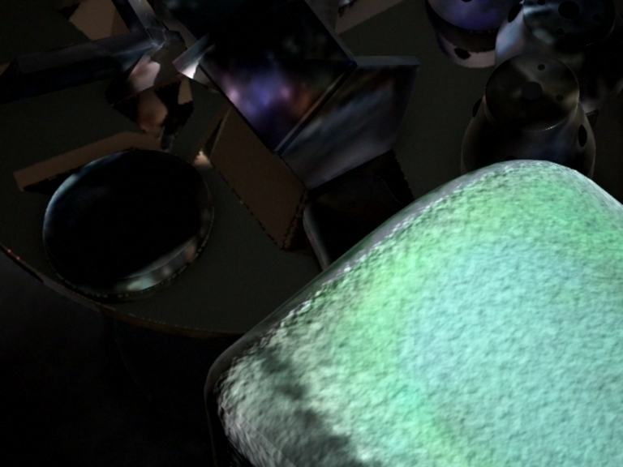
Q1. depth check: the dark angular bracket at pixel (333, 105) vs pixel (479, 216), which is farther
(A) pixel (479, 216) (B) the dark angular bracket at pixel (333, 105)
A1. B

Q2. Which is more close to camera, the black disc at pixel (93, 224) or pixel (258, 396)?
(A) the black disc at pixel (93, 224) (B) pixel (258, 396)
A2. B

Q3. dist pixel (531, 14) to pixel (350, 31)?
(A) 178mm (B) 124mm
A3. B

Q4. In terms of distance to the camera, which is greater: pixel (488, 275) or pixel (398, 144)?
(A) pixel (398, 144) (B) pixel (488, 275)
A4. A

